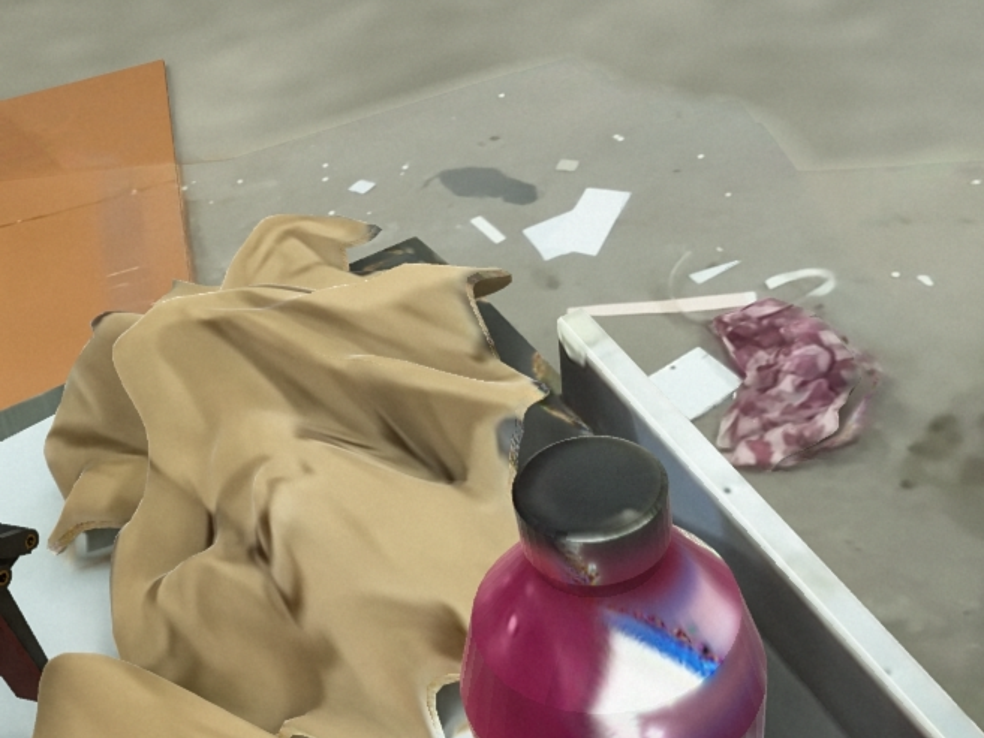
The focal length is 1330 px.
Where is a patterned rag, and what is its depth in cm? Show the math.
Pixel: (787, 421)
Edges: (741, 383), (859, 380)
Size in the image = sqrt((859 - 741)^2 + (383 - 380)^2) = 118 px
True size: about 15.8 cm
Depth = focal length * true size / size in the image = 1330 * 15.8 / 118 = 178.1 cm
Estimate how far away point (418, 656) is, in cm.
56.4
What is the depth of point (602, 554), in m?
0.312
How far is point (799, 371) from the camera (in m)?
1.759
